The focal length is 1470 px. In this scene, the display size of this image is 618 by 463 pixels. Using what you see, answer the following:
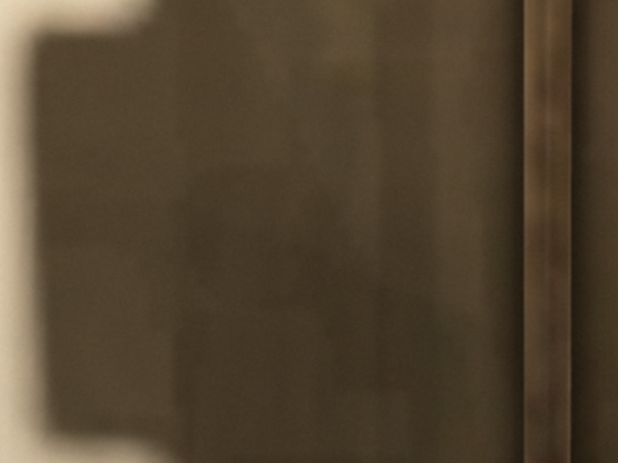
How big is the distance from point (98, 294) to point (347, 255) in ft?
0.060

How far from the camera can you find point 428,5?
105 mm

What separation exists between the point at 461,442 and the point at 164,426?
0.071 ft

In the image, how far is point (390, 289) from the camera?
0.106m

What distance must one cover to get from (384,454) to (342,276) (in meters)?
0.013

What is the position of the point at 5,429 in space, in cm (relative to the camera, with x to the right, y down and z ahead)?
(-2.2, 1.5, 10.9)

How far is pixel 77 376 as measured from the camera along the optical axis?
10.8 centimetres

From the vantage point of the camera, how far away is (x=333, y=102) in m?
0.106

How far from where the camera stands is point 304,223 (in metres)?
0.106

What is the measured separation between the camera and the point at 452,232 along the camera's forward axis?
0.347 feet

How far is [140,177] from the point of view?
4.21 inches

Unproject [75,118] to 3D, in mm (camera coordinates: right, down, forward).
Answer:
(-17, -8, 107)

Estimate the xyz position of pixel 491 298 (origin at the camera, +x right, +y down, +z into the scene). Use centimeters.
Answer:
(1.3, 0.5, 10.6)

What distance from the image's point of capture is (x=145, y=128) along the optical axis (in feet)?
0.350

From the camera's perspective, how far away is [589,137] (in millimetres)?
105
